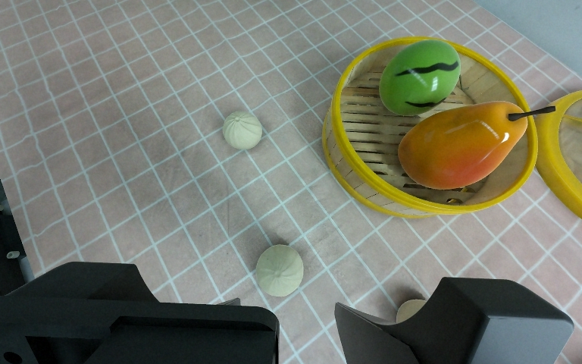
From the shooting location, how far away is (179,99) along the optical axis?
0.27m

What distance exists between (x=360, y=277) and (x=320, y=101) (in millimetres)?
246

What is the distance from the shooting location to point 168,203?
9.03 inches

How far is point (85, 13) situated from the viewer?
31.5cm

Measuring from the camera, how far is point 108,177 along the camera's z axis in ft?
0.78

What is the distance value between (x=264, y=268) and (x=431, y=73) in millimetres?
252

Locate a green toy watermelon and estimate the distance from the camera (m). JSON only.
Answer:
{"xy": [417, 69], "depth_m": 0.174}

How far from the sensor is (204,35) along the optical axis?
0.30 meters

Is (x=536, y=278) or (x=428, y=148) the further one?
(x=536, y=278)

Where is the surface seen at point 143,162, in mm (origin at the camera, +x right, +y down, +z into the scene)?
(-203, -27, 243)

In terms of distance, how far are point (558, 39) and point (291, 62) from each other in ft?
1.45

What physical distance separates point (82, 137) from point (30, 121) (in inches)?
3.44

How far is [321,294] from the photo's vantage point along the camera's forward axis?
204 millimetres

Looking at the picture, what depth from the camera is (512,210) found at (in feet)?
0.76

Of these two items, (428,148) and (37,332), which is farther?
(428,148)

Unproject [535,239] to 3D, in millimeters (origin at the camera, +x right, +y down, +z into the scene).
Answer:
(307, 72, 222)

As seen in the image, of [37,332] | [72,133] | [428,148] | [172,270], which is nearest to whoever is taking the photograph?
[37,332]

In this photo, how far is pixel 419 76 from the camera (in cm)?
17.4

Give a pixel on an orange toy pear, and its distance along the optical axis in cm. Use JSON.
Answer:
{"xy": [474, 155], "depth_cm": 14.8}
